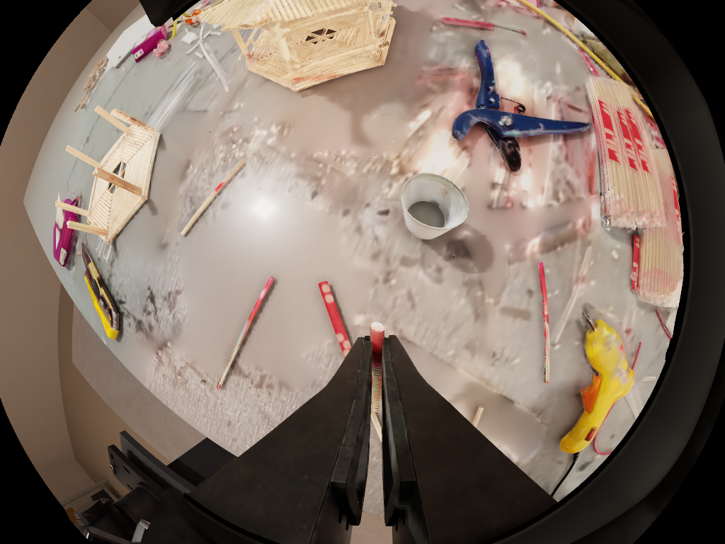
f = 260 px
* **less depth (the utility knife near <92, 273> vs the white cup near <424, 193>):** the white cup
* **camera range to the spot at <510, 312>:** 20.1 cm
* **lens-to-beige stick pavilion model near <304, 59> distance:** 23.4 cm
* **the yellow hot glue gun near <614, 366> depth:** 16.2 cm
